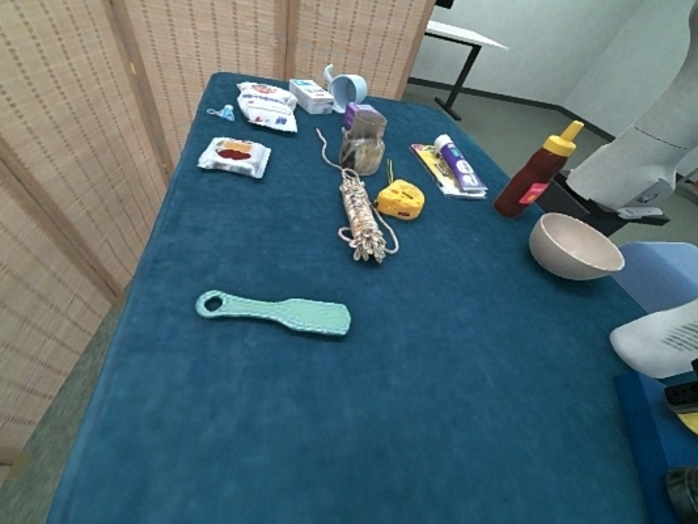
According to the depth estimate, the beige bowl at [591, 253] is 0.46 m from the camera.
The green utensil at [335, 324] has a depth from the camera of 0.27 m.
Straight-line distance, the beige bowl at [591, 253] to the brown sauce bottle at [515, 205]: 0.14 m.
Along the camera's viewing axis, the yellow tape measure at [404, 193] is 0.43 m out.
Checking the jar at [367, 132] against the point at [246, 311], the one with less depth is the point at [246, 311].
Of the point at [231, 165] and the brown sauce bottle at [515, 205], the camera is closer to the point at [231, 165].
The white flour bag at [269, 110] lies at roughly 0.51 m from the camera.
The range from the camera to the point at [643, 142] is 0.57 m.
